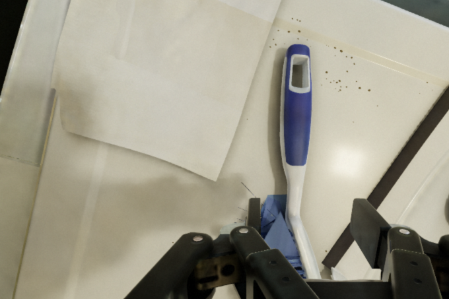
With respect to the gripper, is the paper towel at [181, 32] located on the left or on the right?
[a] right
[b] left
[b]
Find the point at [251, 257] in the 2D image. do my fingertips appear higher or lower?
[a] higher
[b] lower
[a]
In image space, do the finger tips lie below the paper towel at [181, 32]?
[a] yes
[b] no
[a]
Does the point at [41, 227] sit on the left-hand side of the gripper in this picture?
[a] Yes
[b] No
[a]
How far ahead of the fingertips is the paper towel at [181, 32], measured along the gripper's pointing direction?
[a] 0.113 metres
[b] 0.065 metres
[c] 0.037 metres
[a]
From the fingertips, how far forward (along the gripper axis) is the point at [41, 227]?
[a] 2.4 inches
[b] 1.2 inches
[a]
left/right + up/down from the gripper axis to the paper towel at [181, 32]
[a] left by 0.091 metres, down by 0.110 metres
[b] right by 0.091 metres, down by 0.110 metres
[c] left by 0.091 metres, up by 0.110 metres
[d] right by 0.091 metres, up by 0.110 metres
[c]
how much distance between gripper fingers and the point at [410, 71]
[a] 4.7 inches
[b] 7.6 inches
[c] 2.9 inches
[b]
